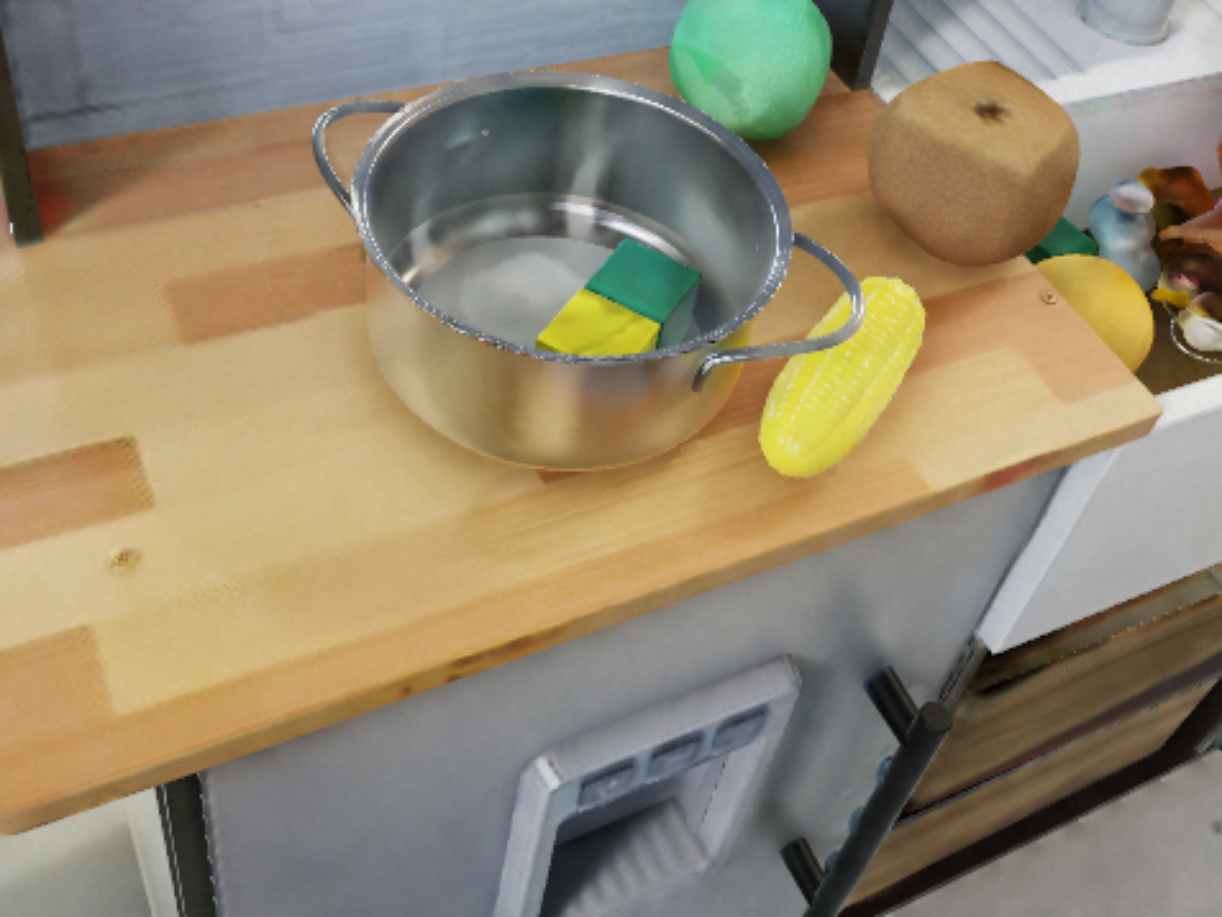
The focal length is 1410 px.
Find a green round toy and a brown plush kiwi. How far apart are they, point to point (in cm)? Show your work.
Green round toy: pixel (762, 88), depth: about 54.5 cm
Brown plush kiwi: pixel (961, 170), depth: about 50.3 cm
Offset in the image plane: about 7.7 cm
Depth offset = 54.5 - 50.3 = 4.2 cm
Straight-line distance = sqrt(offset in the image plane^2 + depth offset^2) = sqrt(7.7^2 + 4.2^2) = 8.8 cm
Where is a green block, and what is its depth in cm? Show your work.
Location: (669, 303)
Edges: (611, 253), (689, 319)
Apparent size = sqrt((689 - 611)^2 + (319 - 253)^2) = 102 px
Actual size: about 3.4 cm
Distance = focal length * actual size / apparent size = 1410 * 3.4 / 102 = 47.0 cm
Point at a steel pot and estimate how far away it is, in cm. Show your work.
Location: (462, 172)
Edges: (366, 320), (783, 194)
Apparent size = sqrt((783 - 366)^2 + (320 - 194)^2) = 436 px
Actual size: about 13.7 cm
Distance = focal length * actual size / apparent size = 1410 * 13.7 / 436 = 44.3 cm
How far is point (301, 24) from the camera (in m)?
0.522
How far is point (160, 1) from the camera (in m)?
0.489
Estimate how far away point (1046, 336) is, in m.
0.521
